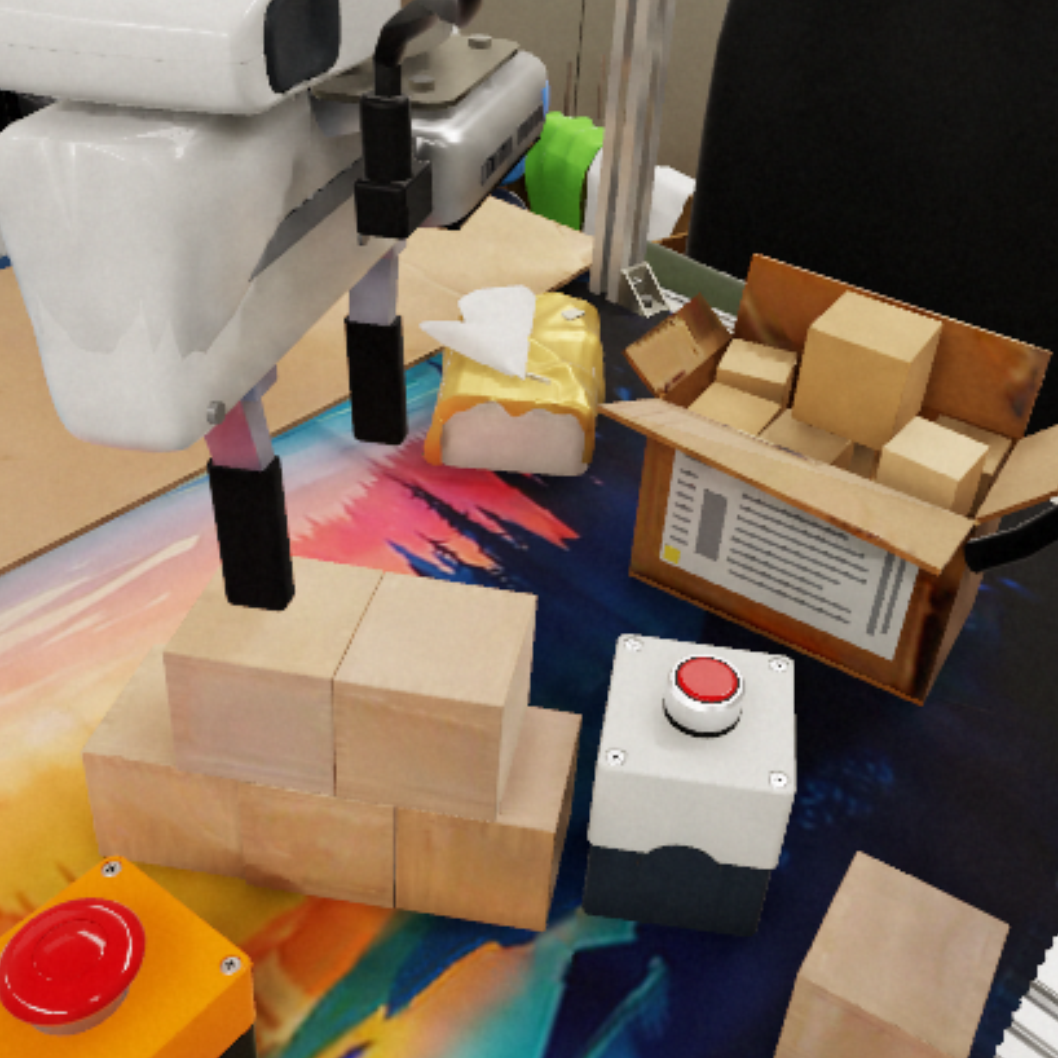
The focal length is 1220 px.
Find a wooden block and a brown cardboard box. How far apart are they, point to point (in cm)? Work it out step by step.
Wooden block: at (135, 777), depth: about 44.9 cm
Brown cardboard box: at (774, 554), depth: about 60.5 cm
Difference in the image plane: about 25.2 cm
Depth difference = 60.5 - 44.9 = 15.6 cm
Straight-line distance = sqrt(difference in the image plane^2 + depth difference^2) = sqrt(25.2^2 + 15.6^2) = 29.6 cm
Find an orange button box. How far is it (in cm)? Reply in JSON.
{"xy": [76, 1002], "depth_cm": 34.5}
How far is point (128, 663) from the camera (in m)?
0.560
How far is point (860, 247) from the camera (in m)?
1.403
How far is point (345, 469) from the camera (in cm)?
70.8
